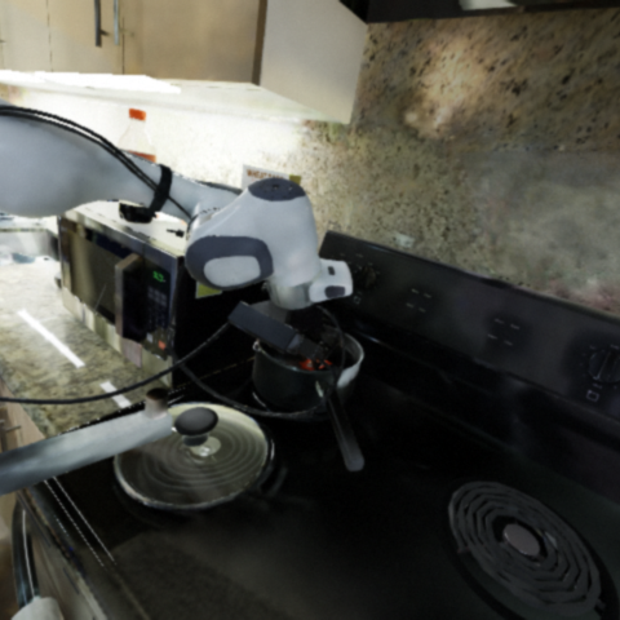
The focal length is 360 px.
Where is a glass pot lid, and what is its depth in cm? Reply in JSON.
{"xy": [171, 481], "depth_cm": 44.7}
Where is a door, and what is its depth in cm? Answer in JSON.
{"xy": [22, 45], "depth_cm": 110.0}
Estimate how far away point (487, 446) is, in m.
0.667
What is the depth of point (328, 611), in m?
0.365
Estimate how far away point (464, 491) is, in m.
0.538
